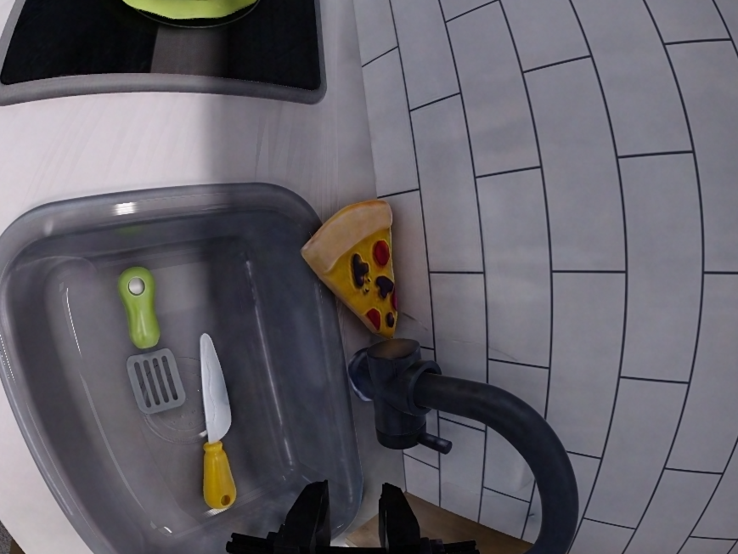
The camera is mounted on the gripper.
Nearer to camera: the utensil seen at (215, 391), or the spatula seen at (144, 314)?
Answer: spatula
Need depth of the toy pizza slice seen at (363, 245) from the camera. [centimeters] Number only.
Answer: 18.3
distance from camera to the surface at (706, 248)? [centimeters] Number only.
Answer: 7.9
How far does the utensil seen at (215, 391) sit from the spatula seen at (144, 314)? [centimeters] Number only.
Answer: 7.1
Please report the distance between the lens and the tap lever seen at (426, 439). [centimeters] Number only.
Answer: 17.3
